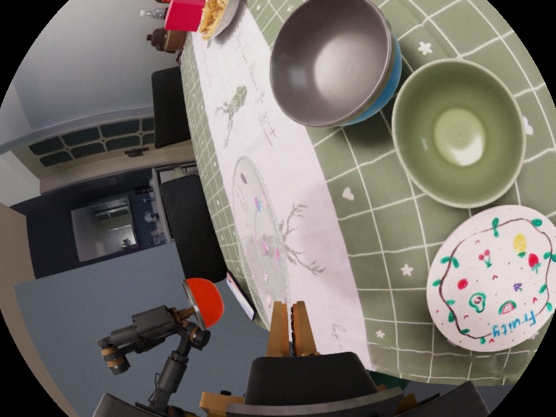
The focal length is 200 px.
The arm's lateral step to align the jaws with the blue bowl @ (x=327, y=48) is 4 cm right.
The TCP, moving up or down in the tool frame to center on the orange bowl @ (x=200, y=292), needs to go 20 cm down.
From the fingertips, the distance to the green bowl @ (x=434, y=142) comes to 16 cm.
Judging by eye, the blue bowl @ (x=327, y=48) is 16 cm from the camera.
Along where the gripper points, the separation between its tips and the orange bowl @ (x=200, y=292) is 21 cm.
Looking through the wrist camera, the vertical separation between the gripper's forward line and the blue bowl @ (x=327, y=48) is 19 cm up.
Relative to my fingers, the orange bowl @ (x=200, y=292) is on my left.
